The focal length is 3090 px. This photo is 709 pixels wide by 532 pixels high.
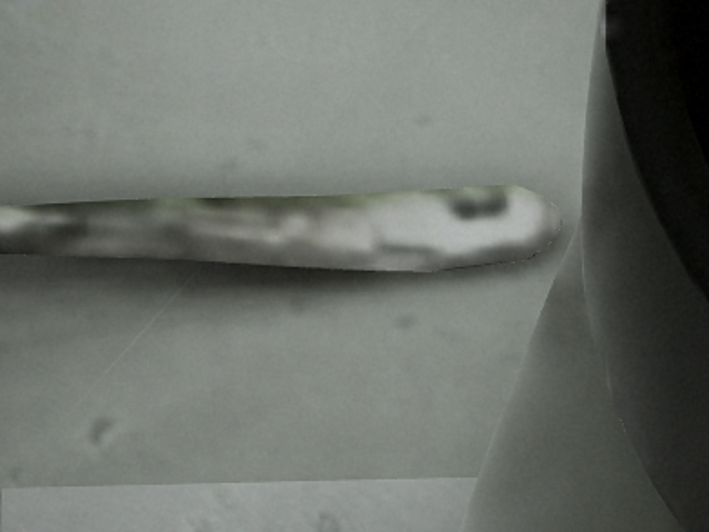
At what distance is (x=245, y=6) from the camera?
517 mm

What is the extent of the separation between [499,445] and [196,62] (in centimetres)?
17.6

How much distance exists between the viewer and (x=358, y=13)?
1.695ft

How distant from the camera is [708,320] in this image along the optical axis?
26.1cm

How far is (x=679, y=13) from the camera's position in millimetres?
284

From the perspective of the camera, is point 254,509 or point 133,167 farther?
point 133,167

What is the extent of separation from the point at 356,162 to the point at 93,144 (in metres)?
0.04

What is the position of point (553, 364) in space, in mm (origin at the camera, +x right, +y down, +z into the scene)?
(21, 10, 320)

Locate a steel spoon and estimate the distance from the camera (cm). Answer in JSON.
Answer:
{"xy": [486, 235], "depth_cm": 48.5}

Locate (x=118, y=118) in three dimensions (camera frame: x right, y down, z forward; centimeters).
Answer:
(-3.8, -2.4, 50.1)

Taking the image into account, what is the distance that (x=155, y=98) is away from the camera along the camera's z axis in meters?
0.50

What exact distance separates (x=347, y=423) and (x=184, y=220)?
0.04m

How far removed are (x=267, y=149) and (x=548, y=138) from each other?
4.6 centimetres

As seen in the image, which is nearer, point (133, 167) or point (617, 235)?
point (617, 235)

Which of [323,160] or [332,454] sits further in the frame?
[323,160]

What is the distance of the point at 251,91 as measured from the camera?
1.657 ft

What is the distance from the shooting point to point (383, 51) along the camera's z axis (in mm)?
512

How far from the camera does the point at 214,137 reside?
49.9 centimetres
